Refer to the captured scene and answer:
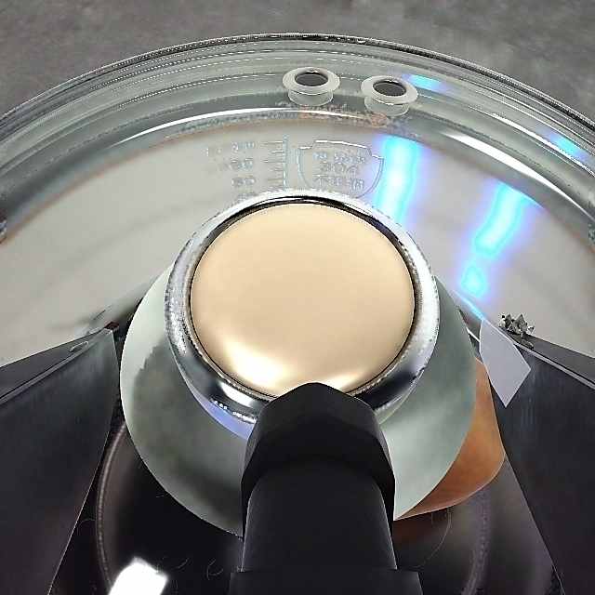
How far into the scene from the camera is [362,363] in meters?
0.109

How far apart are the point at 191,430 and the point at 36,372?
41 mm

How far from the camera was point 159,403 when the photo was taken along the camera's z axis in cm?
13.4

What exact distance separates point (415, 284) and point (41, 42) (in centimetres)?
37.1

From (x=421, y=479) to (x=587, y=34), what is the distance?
0.378 meters

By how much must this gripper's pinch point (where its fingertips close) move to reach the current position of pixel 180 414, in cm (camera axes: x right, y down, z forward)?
(-2.3, 1.1, 0.3)

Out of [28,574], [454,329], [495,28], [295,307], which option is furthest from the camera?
[495,28]

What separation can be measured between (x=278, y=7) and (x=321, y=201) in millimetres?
343

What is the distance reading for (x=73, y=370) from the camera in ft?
0.338

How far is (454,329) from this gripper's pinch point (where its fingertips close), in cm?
3.4

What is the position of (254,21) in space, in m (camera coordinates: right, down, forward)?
(-0.026, -0.164, 0.423)

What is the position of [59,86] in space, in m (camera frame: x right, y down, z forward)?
(-0.069, -0.061, 0.205)

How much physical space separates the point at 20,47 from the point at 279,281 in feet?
1.196

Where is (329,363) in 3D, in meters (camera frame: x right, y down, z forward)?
(0.005, 0.010, 0.108)

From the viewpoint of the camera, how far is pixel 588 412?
8.9 centimetres

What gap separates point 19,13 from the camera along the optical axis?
0.425 m

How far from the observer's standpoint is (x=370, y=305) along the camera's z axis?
0.112 metres

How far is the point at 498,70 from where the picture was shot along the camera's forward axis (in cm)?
40.5

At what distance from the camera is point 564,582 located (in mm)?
97

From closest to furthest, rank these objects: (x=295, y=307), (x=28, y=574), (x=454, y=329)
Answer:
(x=28, y=574) < (x=295, y=307) < (x=454, y=329)

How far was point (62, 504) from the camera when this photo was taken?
10.0cm

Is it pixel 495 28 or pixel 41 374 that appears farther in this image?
pixel 495 28

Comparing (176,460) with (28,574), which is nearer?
(28,574)

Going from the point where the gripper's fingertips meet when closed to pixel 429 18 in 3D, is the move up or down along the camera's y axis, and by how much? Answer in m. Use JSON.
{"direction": "up", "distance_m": 0.178}

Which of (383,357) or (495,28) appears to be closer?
(383,357)

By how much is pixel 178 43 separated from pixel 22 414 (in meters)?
0.366

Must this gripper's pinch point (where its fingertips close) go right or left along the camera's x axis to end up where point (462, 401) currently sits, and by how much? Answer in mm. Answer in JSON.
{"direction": "right", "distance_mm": 31}
